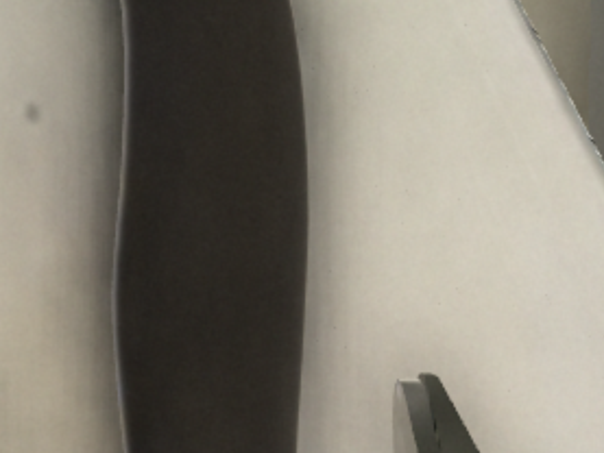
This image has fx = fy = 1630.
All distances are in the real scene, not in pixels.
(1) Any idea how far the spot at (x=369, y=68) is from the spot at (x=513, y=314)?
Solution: 28 millimeters
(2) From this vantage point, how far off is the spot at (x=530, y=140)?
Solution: 156 millimeters
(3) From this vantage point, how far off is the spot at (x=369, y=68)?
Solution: 154 millimeters
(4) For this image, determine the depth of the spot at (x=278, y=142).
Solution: 143 millimeters
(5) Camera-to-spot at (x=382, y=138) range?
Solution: 155 millimeters
